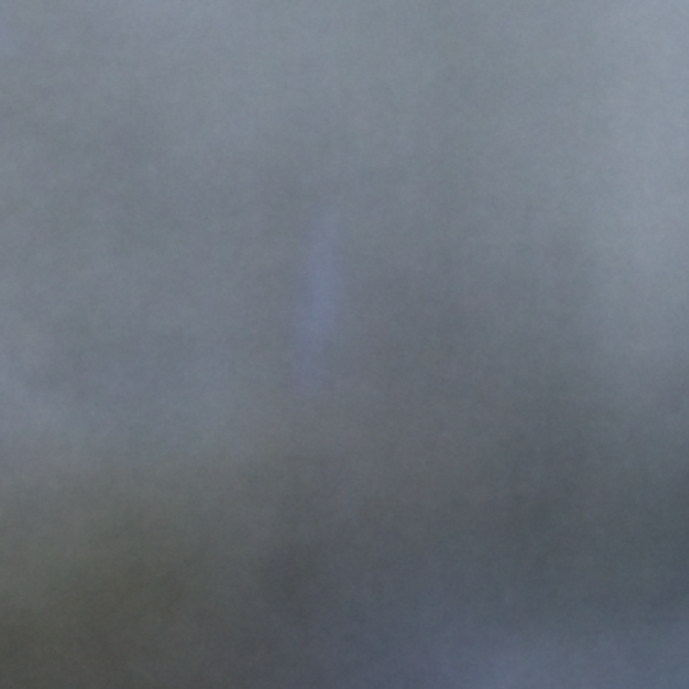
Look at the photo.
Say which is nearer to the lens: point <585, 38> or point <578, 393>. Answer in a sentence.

It's point <585, 38>.

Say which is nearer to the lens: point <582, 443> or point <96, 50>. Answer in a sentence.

It's point <96, 50>.

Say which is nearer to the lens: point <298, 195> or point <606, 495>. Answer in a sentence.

It's point <298, 195>.

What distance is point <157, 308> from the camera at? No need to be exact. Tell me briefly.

Roughly 0.46 metres from the viewpoint.

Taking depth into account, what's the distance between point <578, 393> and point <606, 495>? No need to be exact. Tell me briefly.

approx 0.08 metres

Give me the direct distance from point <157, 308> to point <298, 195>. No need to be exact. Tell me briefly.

About 0.09 metres.

